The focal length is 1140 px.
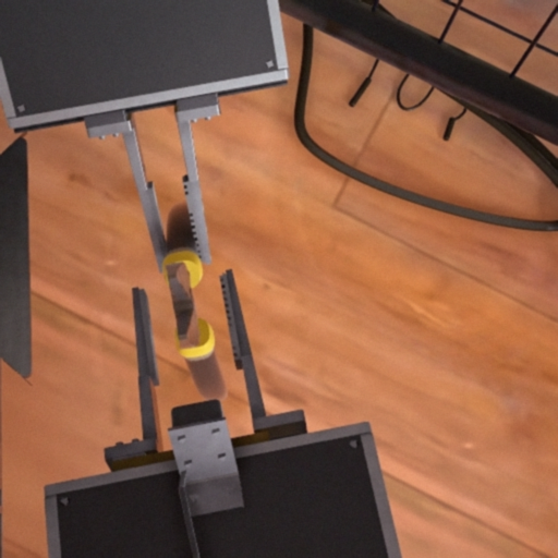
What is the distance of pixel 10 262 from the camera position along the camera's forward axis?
86.9cm

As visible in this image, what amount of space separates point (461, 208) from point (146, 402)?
1.838 feet

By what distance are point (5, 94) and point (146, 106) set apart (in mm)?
78

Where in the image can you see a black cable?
(304, 135)

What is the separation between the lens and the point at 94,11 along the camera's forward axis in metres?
0.62

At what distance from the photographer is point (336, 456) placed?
544 millimetres

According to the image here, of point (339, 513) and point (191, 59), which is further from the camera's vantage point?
point (191, 59)

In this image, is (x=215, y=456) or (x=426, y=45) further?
(x=426, y=45)

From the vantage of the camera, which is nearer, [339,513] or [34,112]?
[339,513]

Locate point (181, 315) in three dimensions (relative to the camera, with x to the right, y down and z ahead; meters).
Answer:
(-0.053, 0.020, 0.617)

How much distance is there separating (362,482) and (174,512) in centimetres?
8.9

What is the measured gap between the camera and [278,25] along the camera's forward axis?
2.064 ft

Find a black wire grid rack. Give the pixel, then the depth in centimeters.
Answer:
(440, 69), 100.6 centimeters

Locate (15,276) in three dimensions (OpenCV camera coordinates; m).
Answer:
(-0.200, -0.002, 0.866)

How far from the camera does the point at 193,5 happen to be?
2.035 feet

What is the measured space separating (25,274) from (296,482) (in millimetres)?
398

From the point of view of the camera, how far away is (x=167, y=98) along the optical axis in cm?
63.9

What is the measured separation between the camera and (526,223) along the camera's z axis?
1.07m

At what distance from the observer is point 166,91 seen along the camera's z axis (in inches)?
25.10
